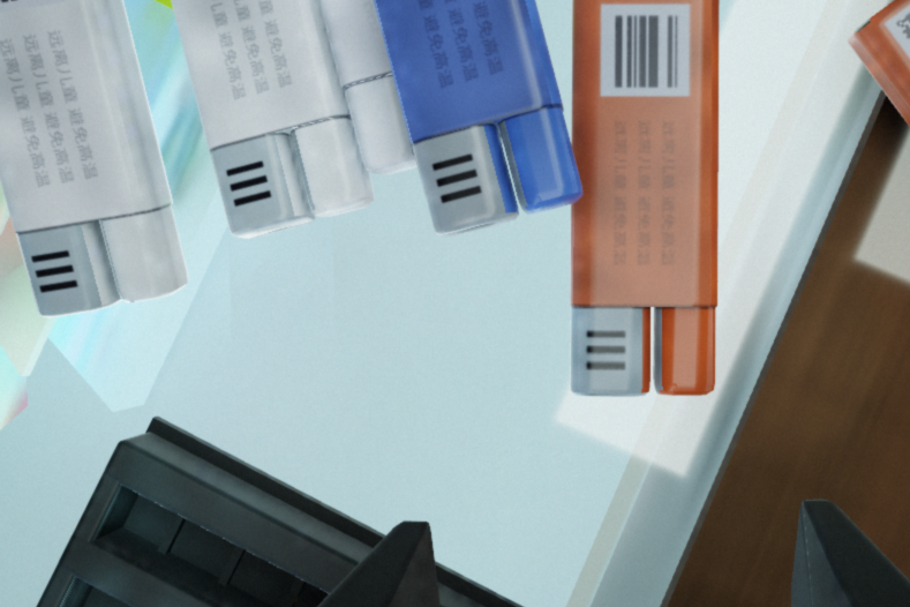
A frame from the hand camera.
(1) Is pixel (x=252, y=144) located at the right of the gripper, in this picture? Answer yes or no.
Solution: no
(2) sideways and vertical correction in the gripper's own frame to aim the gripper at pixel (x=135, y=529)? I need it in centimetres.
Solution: 8.5 cm to the left; 5.5 cm down
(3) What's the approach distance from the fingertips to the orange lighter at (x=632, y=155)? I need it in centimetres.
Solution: 8.5 cm
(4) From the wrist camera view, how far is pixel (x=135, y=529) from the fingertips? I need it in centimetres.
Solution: 11.7 cm
